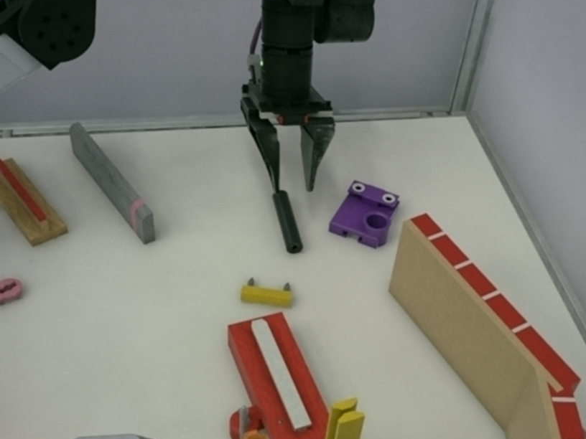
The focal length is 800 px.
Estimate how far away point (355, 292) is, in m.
0.899
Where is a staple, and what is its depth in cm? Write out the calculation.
Location: (280, 300)
Edges: (242, 288), (291, 295)
Size in pixels = √((291 - 242)² + (295 - 288)²) = 49 px
Real size ≈ 5.4 cm
Depth = focal length · real size / size in pixels = 800 · 5.4 / 49 = 88.2 cm
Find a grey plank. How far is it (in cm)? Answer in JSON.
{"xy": [83, 140], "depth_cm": 95.2}
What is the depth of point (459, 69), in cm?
119.7
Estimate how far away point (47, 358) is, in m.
0.789
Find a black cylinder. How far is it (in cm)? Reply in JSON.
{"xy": [286, 209], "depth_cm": 94.7}
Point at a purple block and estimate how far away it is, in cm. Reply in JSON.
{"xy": [374, 216], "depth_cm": 95.4}
